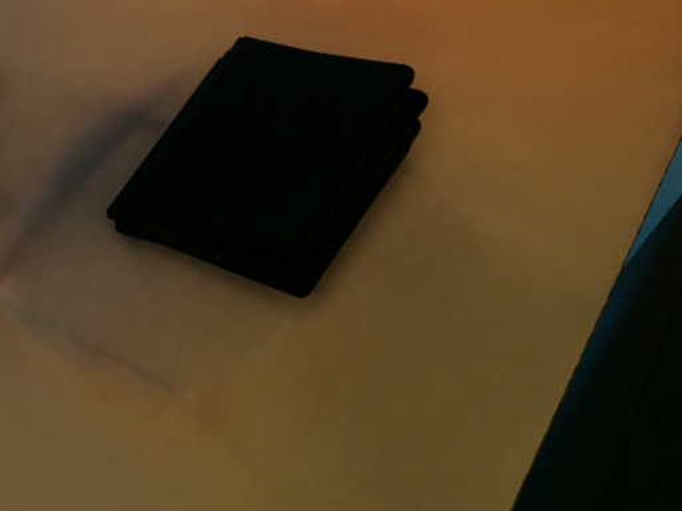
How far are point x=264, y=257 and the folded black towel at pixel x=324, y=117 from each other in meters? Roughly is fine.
Approximately 0.11 m.

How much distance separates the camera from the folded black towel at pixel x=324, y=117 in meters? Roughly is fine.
Approximately 0.49 m.

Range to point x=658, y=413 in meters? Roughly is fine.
Approximately 0.63 m.

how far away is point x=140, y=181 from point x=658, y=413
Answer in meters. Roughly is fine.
Approximately 0.49 m.

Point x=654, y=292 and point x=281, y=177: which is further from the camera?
Point x=654, y=292.

